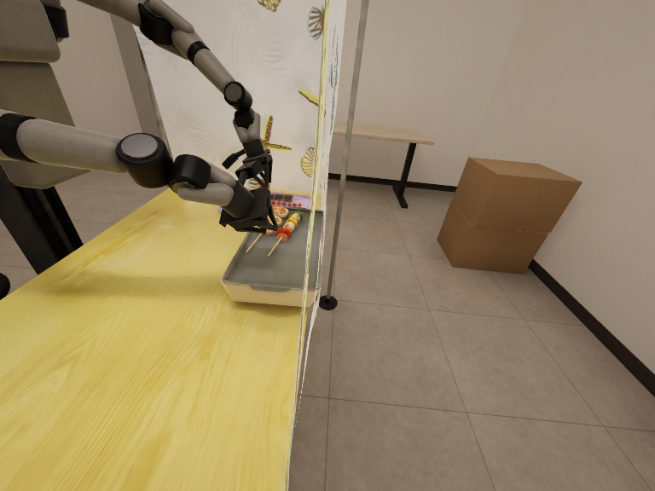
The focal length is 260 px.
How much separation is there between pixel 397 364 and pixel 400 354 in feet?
0.212

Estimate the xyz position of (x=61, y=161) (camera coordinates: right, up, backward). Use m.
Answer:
(-0.377, 0.119, -0.372)

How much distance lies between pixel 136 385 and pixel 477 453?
3.981 feet

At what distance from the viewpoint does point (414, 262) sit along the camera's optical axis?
2.070 m

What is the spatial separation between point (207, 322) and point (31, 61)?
2.440ft

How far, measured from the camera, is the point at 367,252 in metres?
2.121

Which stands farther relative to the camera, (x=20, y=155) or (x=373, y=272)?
(x=373, y=272)

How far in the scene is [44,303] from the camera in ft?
1.699

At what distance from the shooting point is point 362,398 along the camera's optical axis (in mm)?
1147

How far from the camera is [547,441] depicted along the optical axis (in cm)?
106.7

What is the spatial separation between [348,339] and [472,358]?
25.62 inches

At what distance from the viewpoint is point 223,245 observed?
743 mm

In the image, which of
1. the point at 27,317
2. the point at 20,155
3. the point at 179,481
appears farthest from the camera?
the point at 27,317

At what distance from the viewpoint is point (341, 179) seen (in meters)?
1.180

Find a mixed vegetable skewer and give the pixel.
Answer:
(289, 222)

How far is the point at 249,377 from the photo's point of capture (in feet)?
1.416

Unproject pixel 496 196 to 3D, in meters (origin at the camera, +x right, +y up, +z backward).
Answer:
(1.109, 0.321, -1.716)

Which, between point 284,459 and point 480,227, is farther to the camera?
point 480,227
